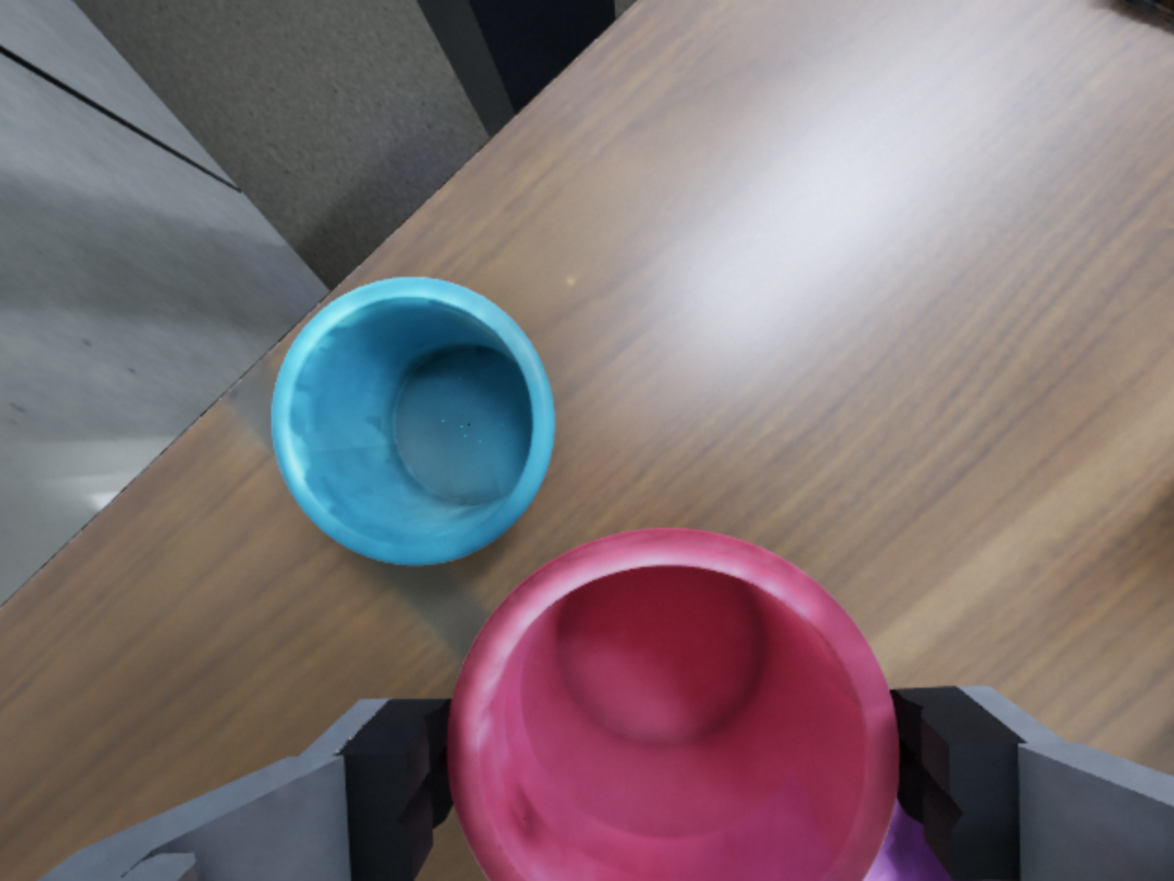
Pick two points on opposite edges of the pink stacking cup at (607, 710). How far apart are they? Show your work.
Actual size: about 6.8 cm
Opposite edges: (449, 710), (894, 710)
Apparent size = 894 - 449 = 445 px
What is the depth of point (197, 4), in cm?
105.7
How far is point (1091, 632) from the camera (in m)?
0.169
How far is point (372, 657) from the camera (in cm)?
18.1
